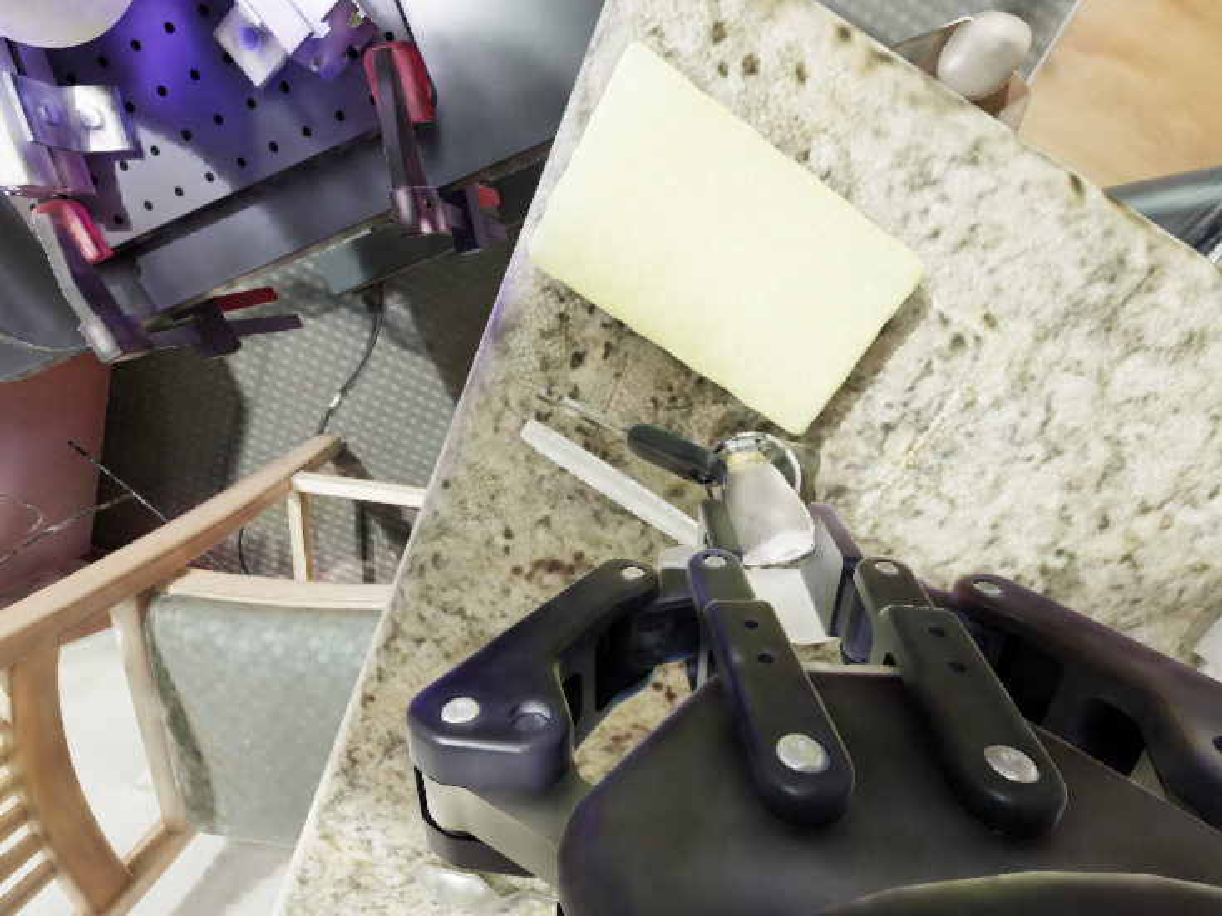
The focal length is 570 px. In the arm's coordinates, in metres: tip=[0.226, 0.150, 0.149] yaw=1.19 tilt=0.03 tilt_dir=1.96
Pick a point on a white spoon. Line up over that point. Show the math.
White spoon: at (625, 494)
Spot straight below the gripper: (730, 462)
Error right in the picture ≈ -0.042 m
Error up in the picture ≈ -0.014 m
Picture right, in the arm's axes = (cos(yaw), sin(yaw)) = (cos(1.19), sin(1.19)) = (0.372, 0.928)
Picture up, in the arm's axes = (-sin(yaw), cos(yaw)) = (-0.928, 0.372)
Move = error right * picture right + error up * picture up = -0.042 * (0.372, 0.928) + (-0.014) * (-0.928, 0.372) = (-0.003, -0.044) m
Target = tip + move = (0.226, 0.150) + (-0.003, -0.044) = (0.223, 0.106) m
Length of the move = sqrt((-0.003)^2 + (-0.044)^2) = 0.044 m
Lined up to begin with (within 0.02 m)? 0.044 >= 0.02, so no
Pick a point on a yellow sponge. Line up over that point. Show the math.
Yellow sponge: at (677, 270)
Spot straight below the gripper: (730, 462)
Error right in the picture ≈ -0.026 m
Error up in the picture ≈ 0.071 m
Picture right, in the arm's axes = (cos(yaw), sin(yaw)) = (cos(1.19), sin(1.19)) = (0.372, 0.928)
Picture up, in the arm's axes = (-sin(yaw), cos(yaw)) = (-0.928, 0.372)
Move = error right * picture right + error up * picture up = -0.026 * (0.372, 0.928) + 0.071 * (-0.928, 0.372) = (-0.076, 0.002) m
Target = tip + move = (0.226, 0.150) + (-0.076, 0.002) = (0.150, 0.152) m
Length of the move = sqrt((-0.076)^2 + 0.002^2) = 0.076 m
Lined up to begin with (within 0.02 m)? 0.076 >= 0.02, so no
